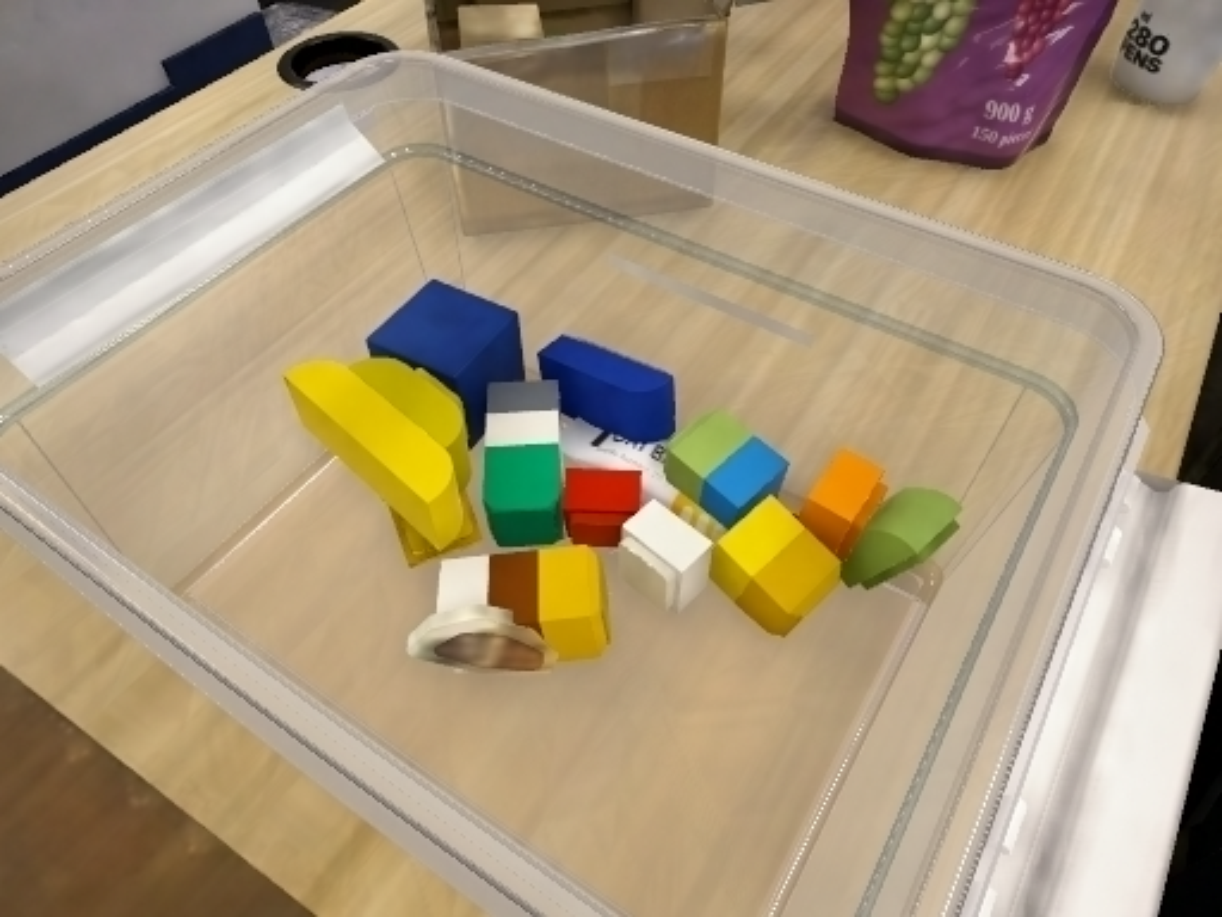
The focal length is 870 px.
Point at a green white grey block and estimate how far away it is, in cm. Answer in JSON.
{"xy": [514, 485], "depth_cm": 35.9}
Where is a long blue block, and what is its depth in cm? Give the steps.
Location: (593, 388)
Opposite edges: (539, 365), (675, 417)
Apparent size = sqrt((675 - 539)**2 + (417 - 365)**2) = 146 px
Real size ~ 6.9 cm
Distance = focal length * real size / apparent size = 870 * 6.9 / 146 = 41.1 cm
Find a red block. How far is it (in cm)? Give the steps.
Location: (593, 490)
Opposite edges: (563, 507), (639, 507)
Apparent size = 639 - 563 = 76 px
Real size ~ 3.1 cm
Distance = focal length * real size / apparent size = 870 * 3.1 / 76 = 35.5 cm
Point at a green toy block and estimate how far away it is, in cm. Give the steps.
Location: (896, 528)
Opposite edges: (850, 587), (942, 494)
Apparent size = sqrt((942 - 850)**2 + (587 - 494)**2) = 131 px
Real size ~ 5.4 cm
Distance = focal length * real size / apparent size = 870 * 5.4 / 131 = 35.9 cm
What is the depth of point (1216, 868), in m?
0.861
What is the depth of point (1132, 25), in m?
0.609
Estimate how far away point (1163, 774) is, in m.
0.197
